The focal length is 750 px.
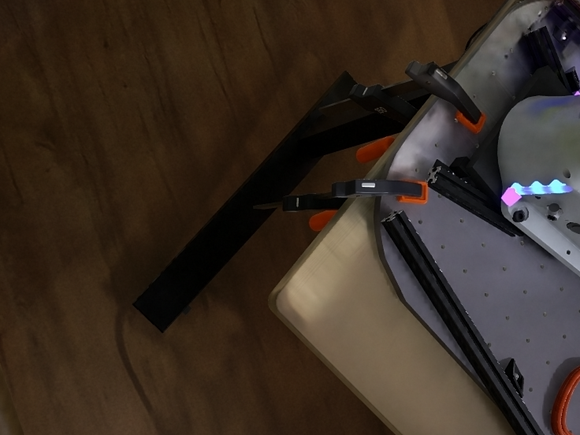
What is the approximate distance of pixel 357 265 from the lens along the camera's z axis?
0.800 m

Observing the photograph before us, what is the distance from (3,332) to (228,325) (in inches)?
17.35

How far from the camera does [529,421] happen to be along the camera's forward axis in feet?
2.778

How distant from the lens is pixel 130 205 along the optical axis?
1477 mm

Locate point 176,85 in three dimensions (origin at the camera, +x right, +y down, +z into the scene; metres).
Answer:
(-0.234, -0.271, 1.541)

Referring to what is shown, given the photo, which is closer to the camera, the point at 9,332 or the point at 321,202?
the point at 321,202

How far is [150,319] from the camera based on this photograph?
136.2 cm

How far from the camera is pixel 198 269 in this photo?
140.5 centimetres

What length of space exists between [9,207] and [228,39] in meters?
0.578

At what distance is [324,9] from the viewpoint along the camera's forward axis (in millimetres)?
1715

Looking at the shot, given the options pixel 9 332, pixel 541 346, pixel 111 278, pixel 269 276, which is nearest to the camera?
pixel 541 346

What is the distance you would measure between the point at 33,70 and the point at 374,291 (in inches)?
35.92

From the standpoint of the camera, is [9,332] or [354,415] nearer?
[9,332]

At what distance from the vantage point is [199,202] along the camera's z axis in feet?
5.063

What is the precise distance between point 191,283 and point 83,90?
43.5 cm

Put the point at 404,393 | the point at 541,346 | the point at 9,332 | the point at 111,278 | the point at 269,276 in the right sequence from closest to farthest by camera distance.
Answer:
the point at 404,393
the point at 541,346
the point at 9,332
the point at 111,278
the point at 269,276

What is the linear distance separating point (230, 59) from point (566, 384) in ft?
3.274

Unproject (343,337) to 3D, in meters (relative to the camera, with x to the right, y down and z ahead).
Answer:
(0.056, 0.126, 0.786)

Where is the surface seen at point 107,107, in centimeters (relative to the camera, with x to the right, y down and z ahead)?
(-36.0, -21.7, 147.3)

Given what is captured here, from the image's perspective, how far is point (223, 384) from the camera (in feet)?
5.033

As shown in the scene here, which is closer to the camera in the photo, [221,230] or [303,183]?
[221,230]

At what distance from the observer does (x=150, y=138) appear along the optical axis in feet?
4.946

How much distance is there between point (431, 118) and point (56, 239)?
840mm
